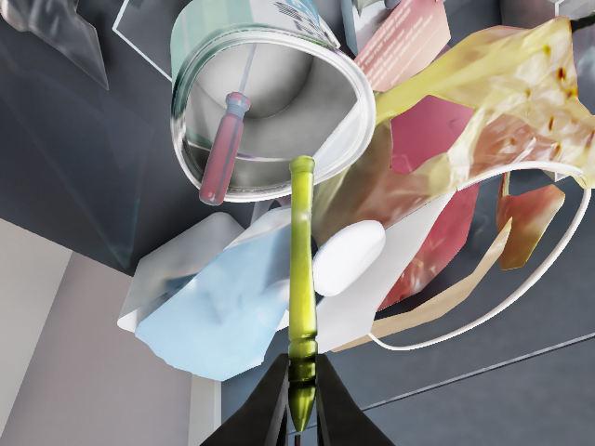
**Quick one: depth of the yellow-green screwdriver @ (300,172)?**
13 centimeters

**Quick one: depth of the red handled screwdriver @ (221,153)?**
17 centimeters

**Quick one: depth of the surface at (530,427)?**
29 centimeters

**Quick one: depth of the surface at (540,177)?**
39 centimeters

**Quick one: depth of the surface at (372,410)?**
36 centimeters

**Quick one: depth of the surface at (297,436)?**
10 centimeters

**In this photo, does the surface at (241,353) lie less than 100 centimeters from the point the shot was taken from?**
Yep

